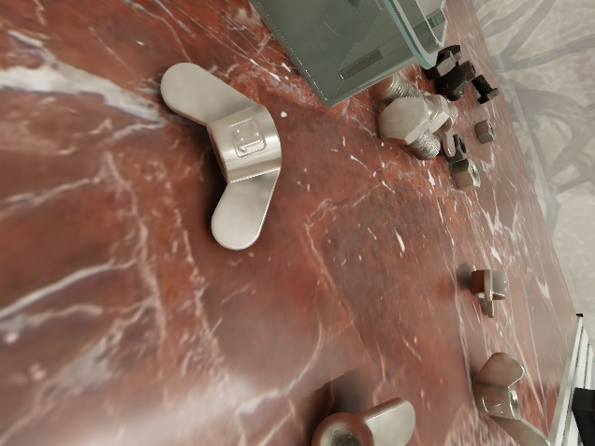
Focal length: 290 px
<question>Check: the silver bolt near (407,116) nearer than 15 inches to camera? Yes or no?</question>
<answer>Yes.</answer>
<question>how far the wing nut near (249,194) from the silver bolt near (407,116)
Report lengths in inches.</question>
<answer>~5.0 inches.</answer>
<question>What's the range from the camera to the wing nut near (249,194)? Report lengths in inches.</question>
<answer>~3.2 inches.</answer>
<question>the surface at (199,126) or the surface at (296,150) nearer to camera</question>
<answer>The surface at (199,126).</answer>
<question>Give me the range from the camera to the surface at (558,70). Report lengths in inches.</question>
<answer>~25.7 inches.</answer>
